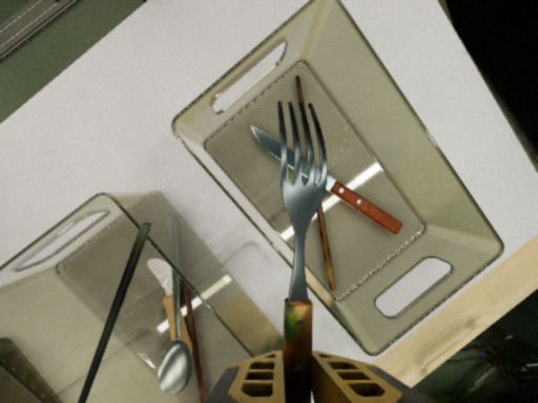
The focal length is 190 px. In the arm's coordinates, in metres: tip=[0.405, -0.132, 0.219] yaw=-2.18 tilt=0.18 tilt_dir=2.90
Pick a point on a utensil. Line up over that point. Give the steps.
Utensil: at (161, 275)
Going straight down, the gripper lands at: (274, 266)
Gap right in the picture ≈ -0.131 m
Gap up in the picture ≈ -0.003 m
Picture right, in the arm's axes = (cos(yaw), sin(yaw)) = (cos(-2.18), sin(-2.18)) = (-0.572, -0.820)
Picture up, in the arm's axes = (-sin(yaw), cos(yaw)) = (0.820, -0.572)
Move = gap right · picture right + gap up · picture up = -0.131 · (-0.572, -0.820) + (-0.003) · (0.820, -0.572) = (0.072, 0.109) m
Goal = tip + move = (0.405, -0.132) + (0.072, 0.109) = (0.477, -0.023) m
Distance to move = √(0.072² + 0.109²) = 0.131 m
Lined up to begin with (within 0.02 m)? 0.131 ≥ 0.02, so no
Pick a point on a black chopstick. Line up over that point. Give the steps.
Black chopstick: at (90, 378)
Going straight down, the gripper lands at: (274, 266)
Gap right in the picture ≈ -0.150 m
Gap up in the picture ≈ -0.046 m
Picture right, in the arm's axes = (cos(yaw), sin(yaw)) = (cos(-2.18), sin(-2.18)) = (-0.572, -0.820)
Picture up, in the arm's axes = (-sin(yaw), cos(yaw)) = (0.820, -0.572)
Move = gap right · picture right + gap up · picture up = -0.150 · (-0.572, -0.820) + (-0.046) · (0.820, -0.572) = (0.048, 0.149) m
Goal = tip + move = (0.405, -0.132) + (0.048, 0.149) = (0.453, 0.017) m
Distance to move = √(0.048² + 0.149²) = 0.157 m
Lined up to begin with (within 0.02 m)? 0.157 ≥ 0.02, so no
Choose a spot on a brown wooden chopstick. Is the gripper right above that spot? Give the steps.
Brown wooden chopstick: at (327, 248)
Going straight down, the gripper lands at: (274, 266)
Gap right in the picture ≈ 0.061 m
Gap up in the picture ≈ 0.026 m
Picture right, in the arm's axes = (cos(yaw), sin(yaw)) = (cos(-2.18), sin(-2.18)) = (-0.572, -0.820)
Picture up, in the arm's axes = (-sin(yaw), cos(yaw)) = (0.820, -0.572)
Move = gap right · picture right + gap up · picture up = 0.061 · (-0.572, -0.820) + 0.026 · (0.820, -0.572) = (-0.014, -0.065) m
Goal = tip + move = (0.405, -0.132) + (-0.014, -0.065) = (0.391, -0.197) m
Distance to move = √((-0.014)² + (-0.065)²) = 0.066 m
Lined up (within 0.02 m)? 0.066 ≥ 0.02, so no
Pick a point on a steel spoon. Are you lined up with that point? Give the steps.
Steel spoon: at (178, 362)
Going straight down, the gripper lands at: (274, 266)
Gap right in the picture ≈ -0.110 m
Gap up in the picture ≈ -0.095 m
Picture right, in the arm's axes = (cos(yaw), sin(yaw)) = (cos(-2.18), sin(-2.18)) = (-0.572, -0.820)
Picture up, in the arm's axes = (-sin(yaw), cos(yaw)) = (0.820, -0.572)
Move = gap right · picture right + gap up · picture up = -0.110 · (-0.572, -0.820) + (-0.095) · (0.820, -0.572) = (-0.015, 0.145) m
Goal = tip + move = (0.405, -0.132) + (-0.015, 0.145) = (0.390, 0.013) m
Distance to move = √((-0.015)² + 0.145²) = 0.146 m
Lined up (within 0.02 m)? 0.146 ≥ 0.02, so no
